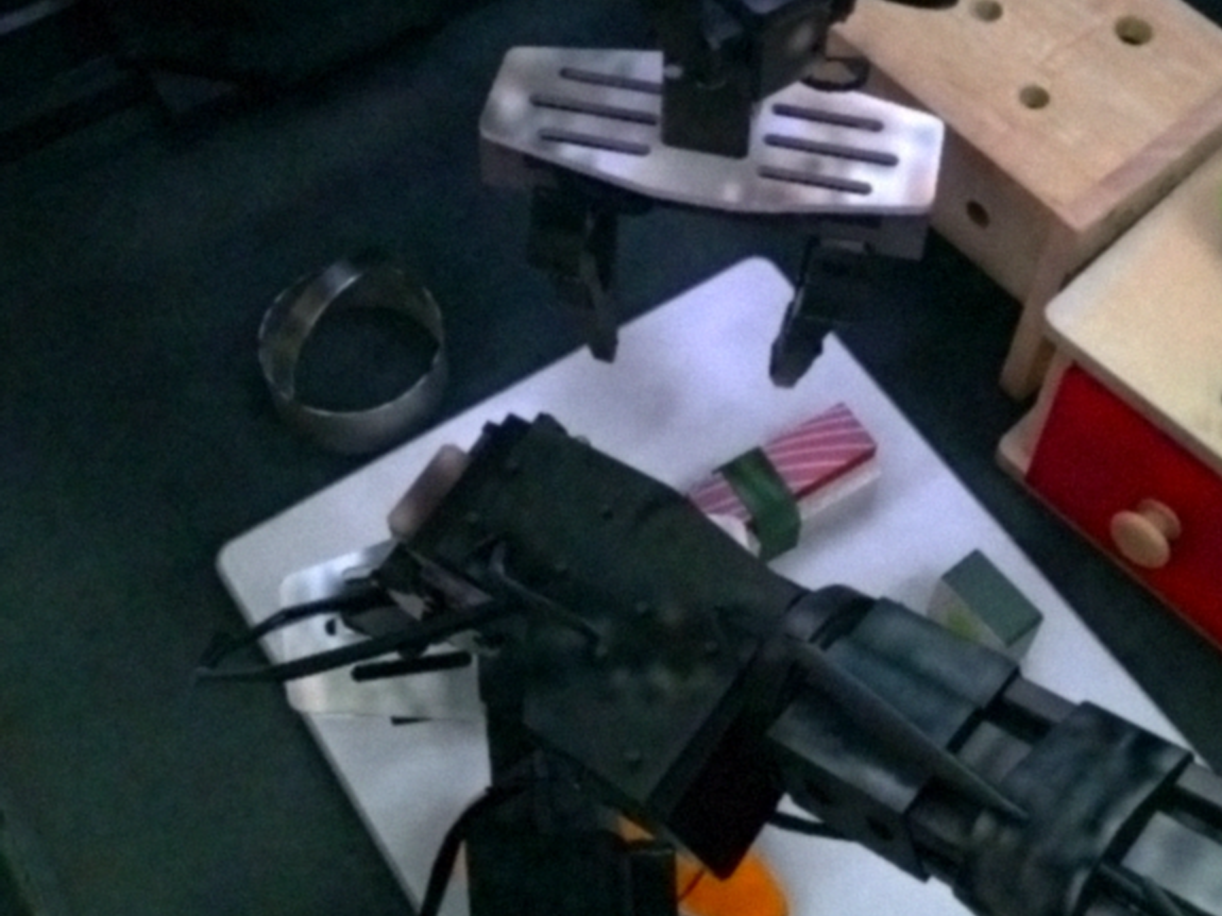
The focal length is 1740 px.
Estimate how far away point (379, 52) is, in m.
0.84
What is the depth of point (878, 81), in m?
0.71
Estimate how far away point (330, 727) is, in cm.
66.5
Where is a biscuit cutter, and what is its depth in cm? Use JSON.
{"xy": [290, 330], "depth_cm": 70.1}
